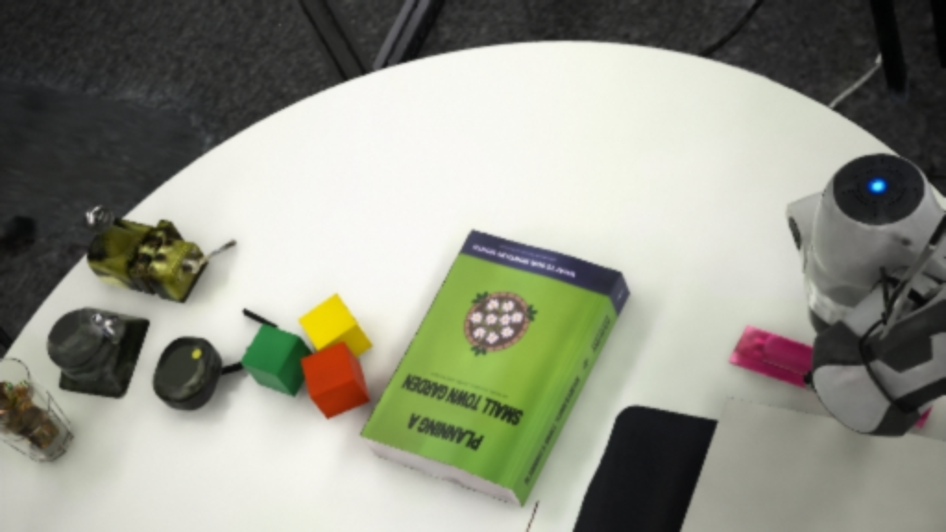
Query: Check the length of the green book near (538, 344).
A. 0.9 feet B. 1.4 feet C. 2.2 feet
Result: A
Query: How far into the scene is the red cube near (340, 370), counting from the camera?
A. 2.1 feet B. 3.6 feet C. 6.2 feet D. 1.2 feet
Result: C
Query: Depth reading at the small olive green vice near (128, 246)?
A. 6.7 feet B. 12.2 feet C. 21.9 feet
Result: A
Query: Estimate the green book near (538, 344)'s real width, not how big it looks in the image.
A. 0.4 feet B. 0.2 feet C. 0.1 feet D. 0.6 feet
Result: D
